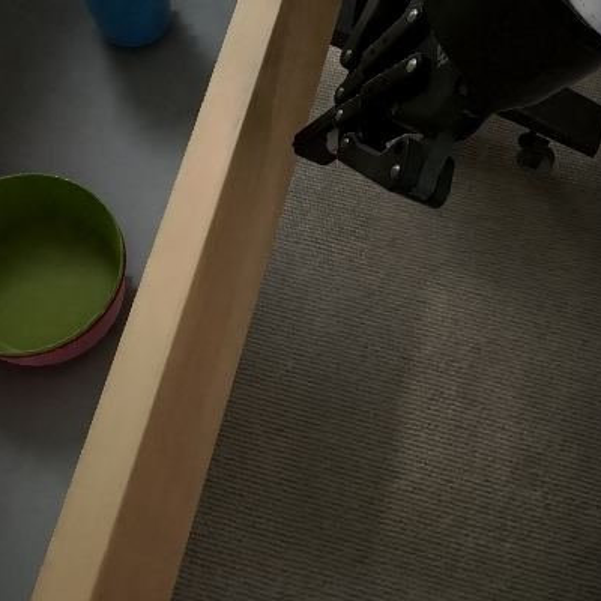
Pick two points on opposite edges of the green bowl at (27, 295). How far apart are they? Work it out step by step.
True size ≈ 11.3 cm
Edge pixels: (21, 174), (21, 356)
Apparent size = 356 − 174 = 182 px
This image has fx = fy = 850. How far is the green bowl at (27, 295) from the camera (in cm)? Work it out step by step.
Distance from the camera = focal length × true size / apparent size = 850 × 11.3 / 182 = 52.8 cm
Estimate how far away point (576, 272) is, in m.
1.16
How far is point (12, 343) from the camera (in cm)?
53.1
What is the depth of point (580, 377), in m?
1.11
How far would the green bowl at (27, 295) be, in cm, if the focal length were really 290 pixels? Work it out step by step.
Distance from the camera = focal length × true size / apparent size = 290 × 11.3 / 182 = 18.0 cm
